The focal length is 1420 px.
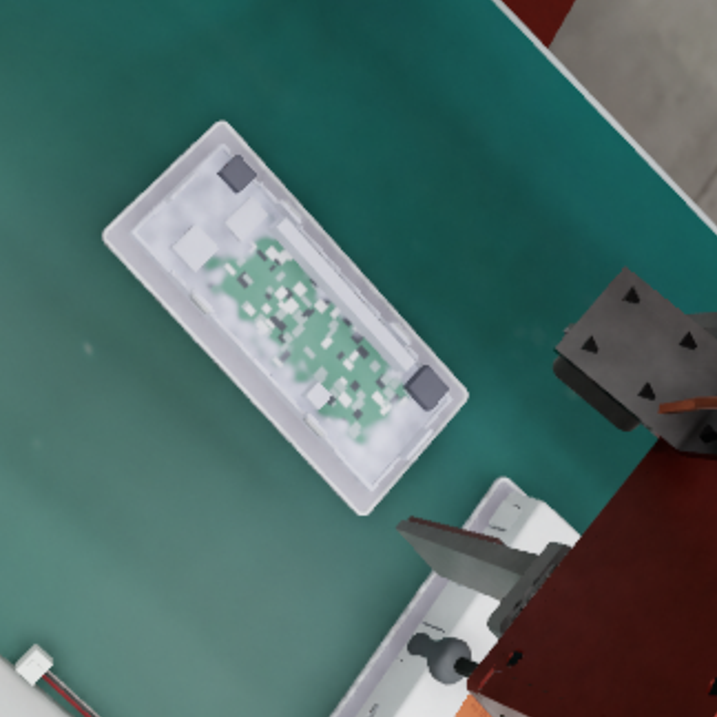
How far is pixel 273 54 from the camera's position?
0.509 m

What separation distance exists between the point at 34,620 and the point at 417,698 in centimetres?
13.1

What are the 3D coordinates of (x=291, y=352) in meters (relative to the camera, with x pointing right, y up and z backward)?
(-0.024, 0.002, -0.504)

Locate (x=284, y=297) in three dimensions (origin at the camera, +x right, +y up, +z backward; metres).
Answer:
(-0.026, 0.022, -0.503)

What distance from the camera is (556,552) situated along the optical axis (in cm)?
33.6

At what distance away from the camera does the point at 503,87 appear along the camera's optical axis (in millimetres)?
546

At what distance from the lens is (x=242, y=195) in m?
0.497

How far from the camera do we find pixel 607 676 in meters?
0.283

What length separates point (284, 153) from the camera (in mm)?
510

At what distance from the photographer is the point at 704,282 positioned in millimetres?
583

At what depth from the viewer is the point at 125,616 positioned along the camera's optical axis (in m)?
0.488

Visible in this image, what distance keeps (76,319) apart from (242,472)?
7.9 centimetres

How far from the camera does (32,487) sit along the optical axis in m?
0.475

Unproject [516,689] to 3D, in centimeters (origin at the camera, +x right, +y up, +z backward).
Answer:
(3.2, -6.6, -30.1)
